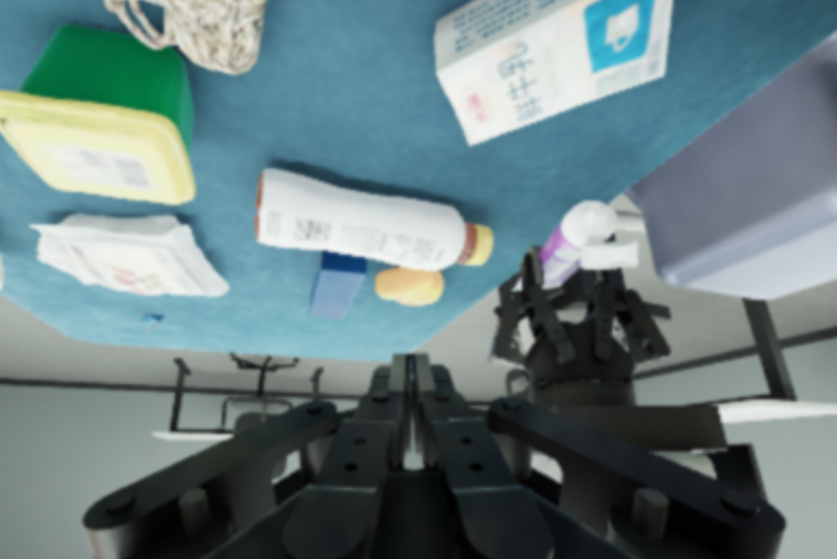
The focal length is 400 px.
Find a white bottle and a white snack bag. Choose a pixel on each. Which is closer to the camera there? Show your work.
White bottle: at (292, 208), depth ≈ 31.9 cm
White snack bag: at (93, 247), depth ≈ 40.7 cm
Comparison: 31.9 < 40.7
Answer: white bottle
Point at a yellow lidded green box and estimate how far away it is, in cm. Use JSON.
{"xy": [89, 50], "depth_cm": 22.2}
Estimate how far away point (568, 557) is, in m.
0.062
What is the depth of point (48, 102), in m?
0.200
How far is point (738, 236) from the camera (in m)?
0.423
